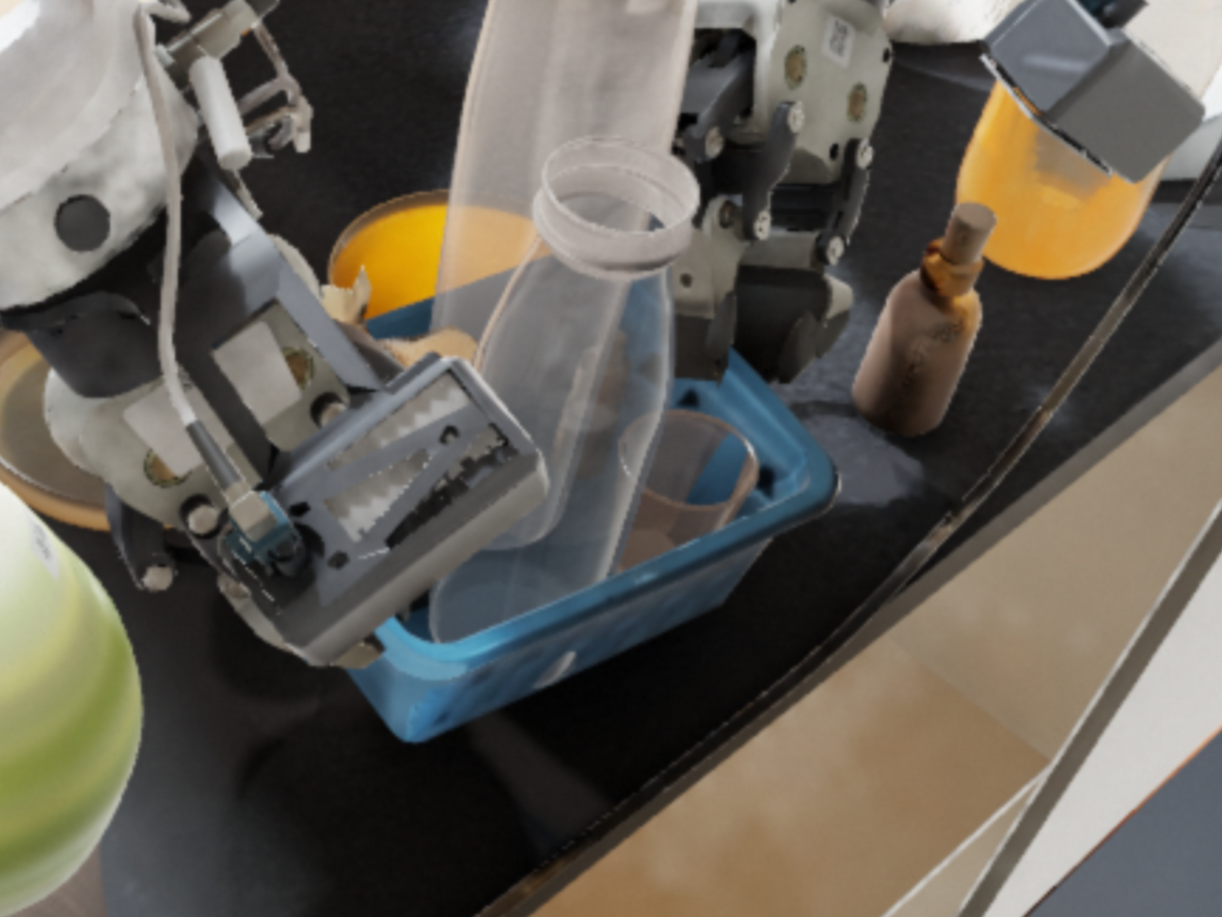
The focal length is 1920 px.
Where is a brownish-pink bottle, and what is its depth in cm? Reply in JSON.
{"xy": [910, 390], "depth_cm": 70.8}
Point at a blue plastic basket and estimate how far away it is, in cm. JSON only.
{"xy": [611, 622], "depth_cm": 60.2}
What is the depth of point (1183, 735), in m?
1.615
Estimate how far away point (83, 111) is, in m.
0.416
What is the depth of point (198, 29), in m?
0.453
